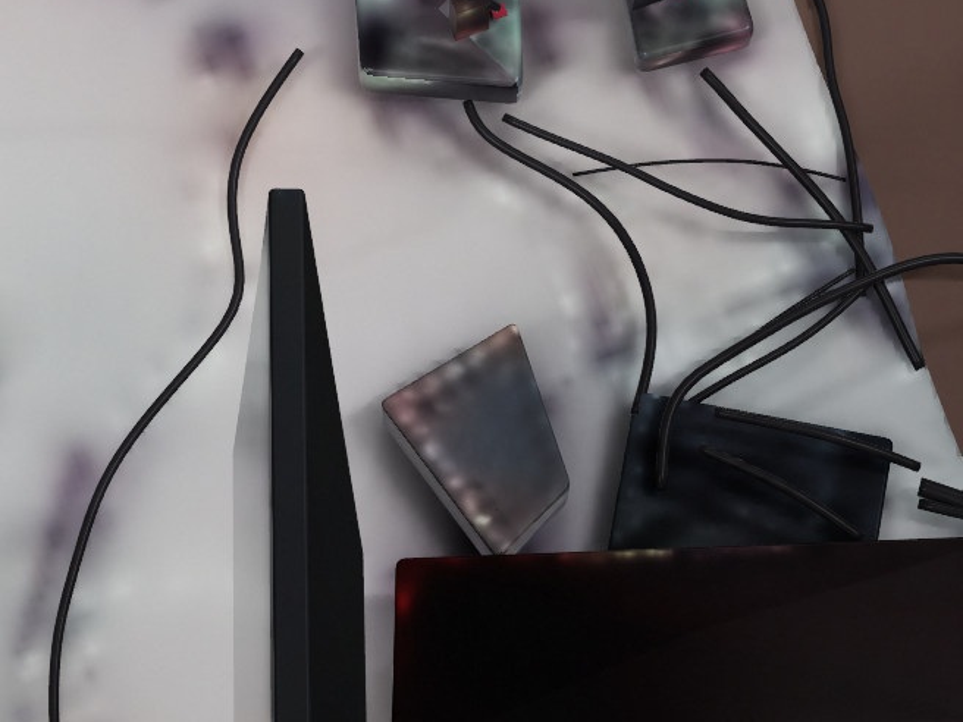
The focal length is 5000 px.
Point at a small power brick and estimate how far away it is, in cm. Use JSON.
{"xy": [457, 405], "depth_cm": 216.6}
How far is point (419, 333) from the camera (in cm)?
220.8
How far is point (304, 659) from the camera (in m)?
1.700
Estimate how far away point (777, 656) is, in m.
2.090
